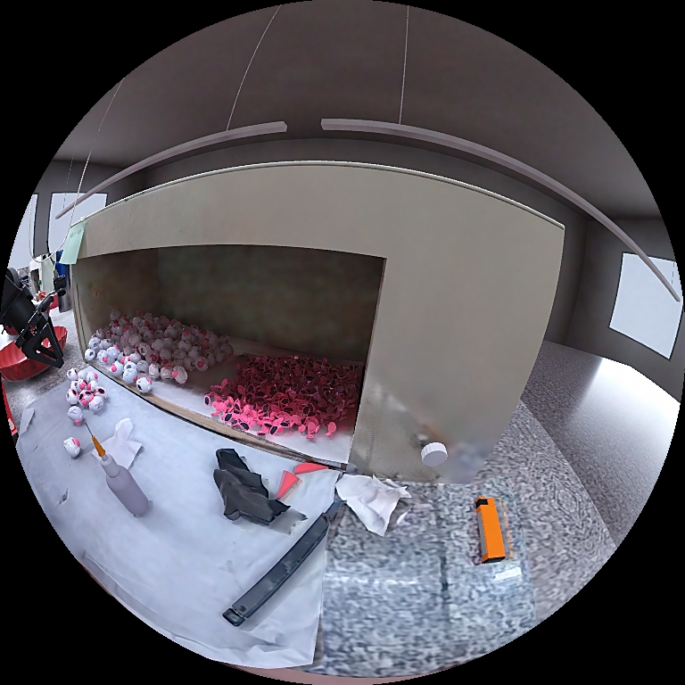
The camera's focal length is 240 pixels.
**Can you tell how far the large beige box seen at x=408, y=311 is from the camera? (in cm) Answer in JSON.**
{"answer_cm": 17}

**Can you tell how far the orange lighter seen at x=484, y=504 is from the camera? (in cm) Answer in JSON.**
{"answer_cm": 18}

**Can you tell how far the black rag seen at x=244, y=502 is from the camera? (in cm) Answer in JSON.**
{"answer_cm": 16}

